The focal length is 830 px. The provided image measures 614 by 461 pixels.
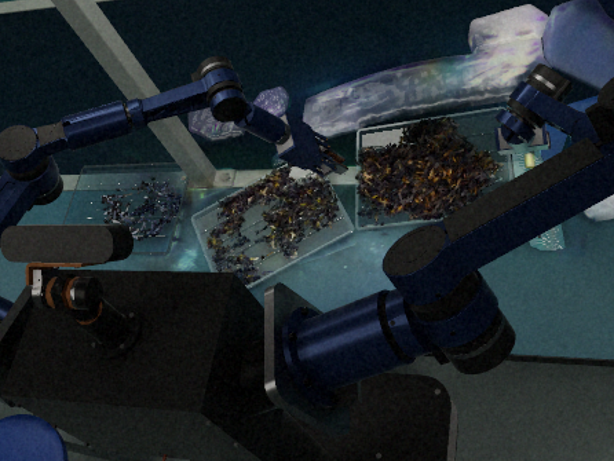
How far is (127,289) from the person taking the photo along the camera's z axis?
3.581 feet

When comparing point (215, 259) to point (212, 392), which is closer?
point (212, 392)

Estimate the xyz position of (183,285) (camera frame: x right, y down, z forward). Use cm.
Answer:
(-15.7, 7.0, 106.6)

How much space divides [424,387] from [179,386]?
3.242ft

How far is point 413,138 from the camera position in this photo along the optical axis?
1.75 metres

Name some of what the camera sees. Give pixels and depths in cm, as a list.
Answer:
- clear plastic bag (512, 37): 180.0 cm
- translucent tray (252, 216): 178.9 cm

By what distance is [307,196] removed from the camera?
1.76 meters

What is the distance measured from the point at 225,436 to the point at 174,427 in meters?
0.07

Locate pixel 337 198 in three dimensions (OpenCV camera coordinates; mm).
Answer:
(64, -66, 1728)

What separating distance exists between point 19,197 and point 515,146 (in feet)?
2.69

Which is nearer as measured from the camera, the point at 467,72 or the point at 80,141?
the point at 80,141

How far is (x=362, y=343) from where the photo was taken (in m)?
0.98

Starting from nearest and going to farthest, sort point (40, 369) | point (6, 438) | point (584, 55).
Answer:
point (40, 369)
point (584, 55)
point (6, 438)

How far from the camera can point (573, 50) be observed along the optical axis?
1.74 m

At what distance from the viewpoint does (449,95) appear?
1.77 meters

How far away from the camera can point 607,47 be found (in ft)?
5.62

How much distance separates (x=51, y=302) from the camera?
955 mm

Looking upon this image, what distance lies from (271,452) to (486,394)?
1180 mm
